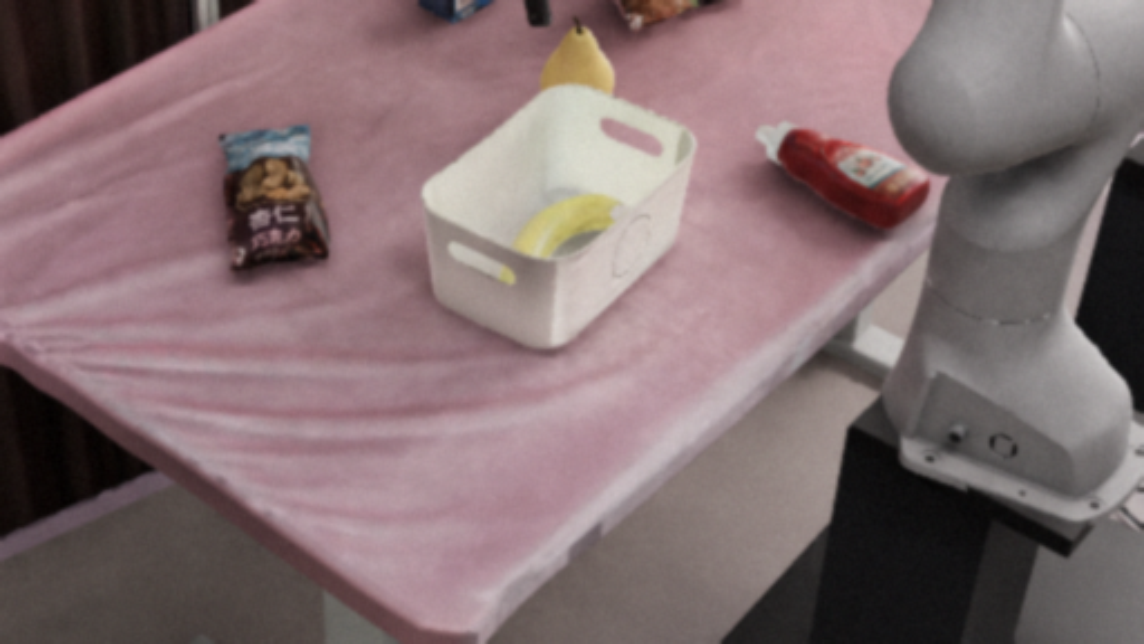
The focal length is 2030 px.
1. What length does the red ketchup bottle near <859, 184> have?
~0.15 metres.
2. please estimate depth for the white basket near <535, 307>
~1.71 metres.
